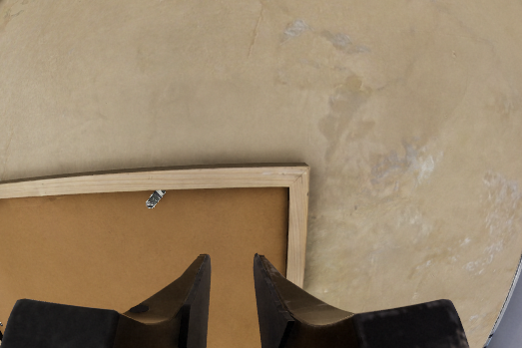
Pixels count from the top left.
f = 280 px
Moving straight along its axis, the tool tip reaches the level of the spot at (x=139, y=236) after 5.8 centimetres.
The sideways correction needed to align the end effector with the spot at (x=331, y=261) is 9.1 centimetres to the right.
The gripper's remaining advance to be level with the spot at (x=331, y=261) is 4.6 centimetres.
